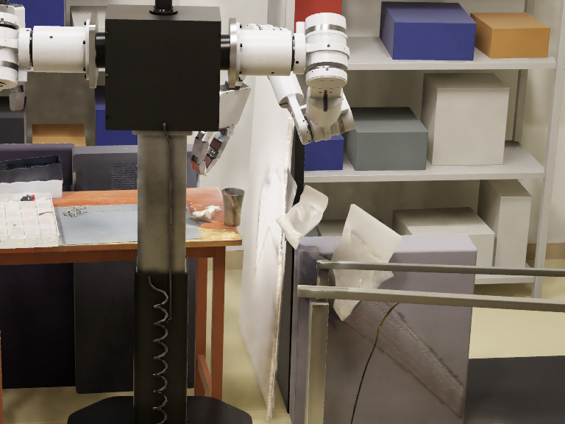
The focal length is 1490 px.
<question>closer one? the large white sheet at pixel (260, 341) / the surface at (386, 205)
A: the large white sheet at pixel (260, 341) B: the surface at (386, 205)</question>
<answer>A: the large white sheet at pixel (260, 341)</answer>
<question>what depth is the surface at (9, 349) at
A: 3.4 m B: 4.9 m</question>
<answer>B: 4.9 m</answer>
<question>Can you tell me whether the surface at (273, 157) or the clear plastic organizer box at pixel (39, 228) is closer to the camera?
A: the surface at (273, 157) B: the clear plastic organizer box at pixel (39, 228)</question>
<answer>B: the clear plastic organizer box at pixel (39, 228)</answer>
<question>Checking: how far is the flared cylinder at pixel (231, 217) from my camera right now?
A: 9.7 m B: 4.3 m C: 6.5 m</question>
<answer>B: 4.3 m</answer>
<question>How far does the surface at (482, 323) lie from the point of view of this shot?
A: 16.5 m B: 5.5 m C: 11.4 m D: 7.9 m</question>
<answer>B: 5.5 m</answer>
